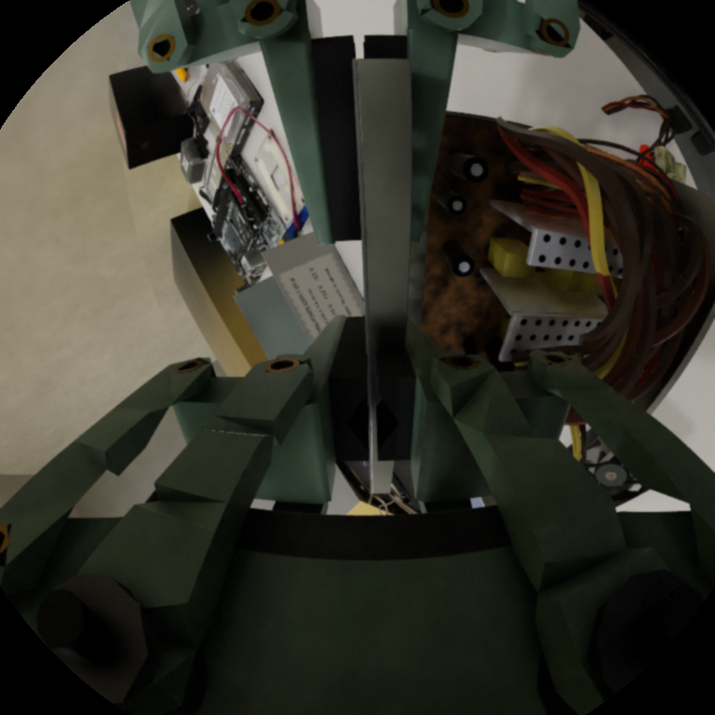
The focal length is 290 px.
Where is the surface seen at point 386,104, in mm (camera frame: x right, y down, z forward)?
(5, -39, 33)

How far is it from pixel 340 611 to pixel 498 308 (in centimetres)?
15.7

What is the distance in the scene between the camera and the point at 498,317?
0.148 metres

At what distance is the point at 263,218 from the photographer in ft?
1.125

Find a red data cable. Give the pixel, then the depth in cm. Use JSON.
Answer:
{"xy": [294, 211], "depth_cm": 28.8}

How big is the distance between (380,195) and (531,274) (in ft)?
0.318

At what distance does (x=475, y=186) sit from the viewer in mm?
103

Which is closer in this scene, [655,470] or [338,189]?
[655,470]

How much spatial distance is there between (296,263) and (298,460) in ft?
0.842

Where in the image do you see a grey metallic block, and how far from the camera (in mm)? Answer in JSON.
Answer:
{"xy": [188, 155], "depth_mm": 375}

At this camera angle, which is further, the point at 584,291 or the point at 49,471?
the point at 584,291

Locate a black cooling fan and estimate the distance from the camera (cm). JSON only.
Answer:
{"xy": [200, 121], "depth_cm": 33.6}

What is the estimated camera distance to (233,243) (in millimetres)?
463

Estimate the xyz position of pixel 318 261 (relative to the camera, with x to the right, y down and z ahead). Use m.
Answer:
(-0.040, -0.099, 0.288)

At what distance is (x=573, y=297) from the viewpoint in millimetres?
107

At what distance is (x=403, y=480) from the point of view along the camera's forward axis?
1.354 feet

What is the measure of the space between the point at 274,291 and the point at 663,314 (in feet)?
1.409

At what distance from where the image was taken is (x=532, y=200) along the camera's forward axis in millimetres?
82

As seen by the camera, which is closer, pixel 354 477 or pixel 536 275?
pixel 536 275

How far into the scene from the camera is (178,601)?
0.012 meters
